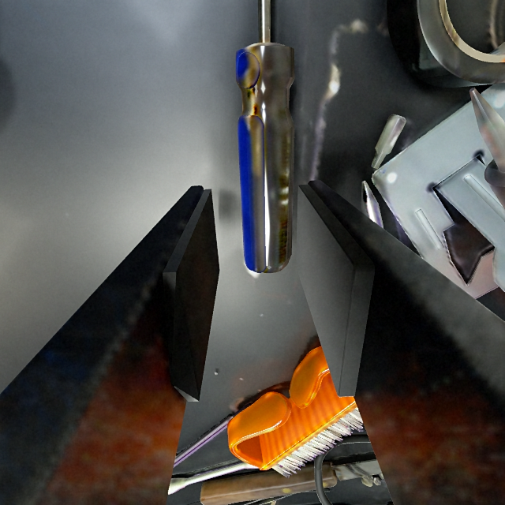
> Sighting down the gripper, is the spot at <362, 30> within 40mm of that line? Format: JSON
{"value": false}
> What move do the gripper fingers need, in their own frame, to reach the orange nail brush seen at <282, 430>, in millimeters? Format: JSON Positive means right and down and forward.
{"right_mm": 14, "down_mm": 118, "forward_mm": 10}
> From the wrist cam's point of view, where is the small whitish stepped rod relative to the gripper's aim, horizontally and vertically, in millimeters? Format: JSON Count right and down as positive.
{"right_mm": 45, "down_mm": -24}
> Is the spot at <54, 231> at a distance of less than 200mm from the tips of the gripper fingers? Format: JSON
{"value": true}
